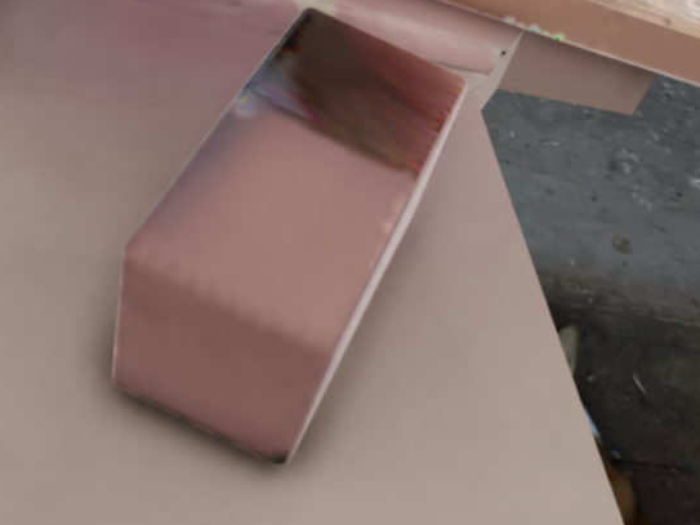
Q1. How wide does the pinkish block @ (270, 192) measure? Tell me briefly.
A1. Approximately 0.047 metres.

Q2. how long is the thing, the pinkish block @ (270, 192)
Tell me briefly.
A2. I'd put the pinkish block @ (270, 192) at 0.103 metres.

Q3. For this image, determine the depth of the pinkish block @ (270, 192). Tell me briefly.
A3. Somewhere near 0.196 metres.

